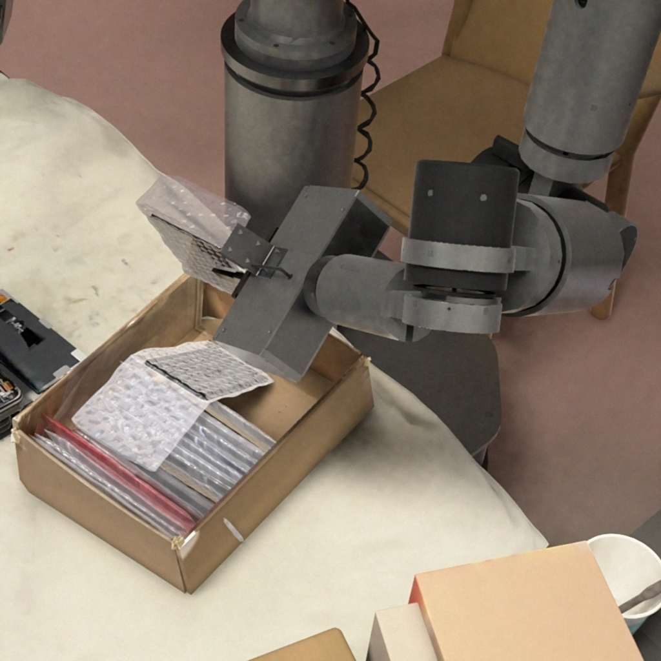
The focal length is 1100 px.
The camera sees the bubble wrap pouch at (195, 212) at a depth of 0.90 meters.
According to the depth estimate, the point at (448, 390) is 1.65 meters from the camera.
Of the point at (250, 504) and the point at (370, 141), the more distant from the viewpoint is the point at (370, 141).
